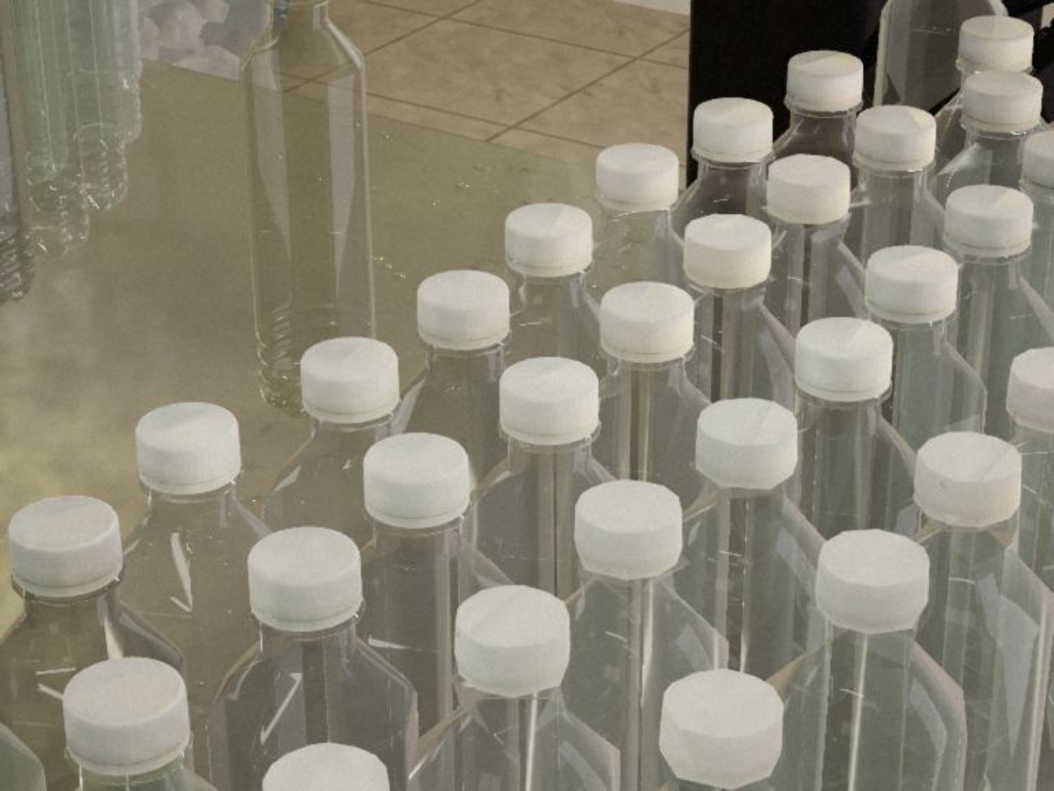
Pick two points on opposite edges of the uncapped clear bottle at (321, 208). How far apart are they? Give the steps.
True size ≈ 5.5 cm
Edges: (248, 212), (369, 206)
Size in pixels = √((369 - 248)² + (212 - 206)²) = 121 px
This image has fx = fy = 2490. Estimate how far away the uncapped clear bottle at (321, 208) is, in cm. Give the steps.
Distance from the camera = focal length × true size / size in pixels = 2490 × 5.5 / 121 = 113.2 cm
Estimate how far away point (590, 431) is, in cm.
74.1
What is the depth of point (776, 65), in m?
1.446
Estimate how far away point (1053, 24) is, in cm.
112.0
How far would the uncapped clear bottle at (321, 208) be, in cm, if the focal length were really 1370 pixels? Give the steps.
Distance from the camera = focal length × true size / size in pixels = 1370 × 5.5 / 121 = 62.3 cm
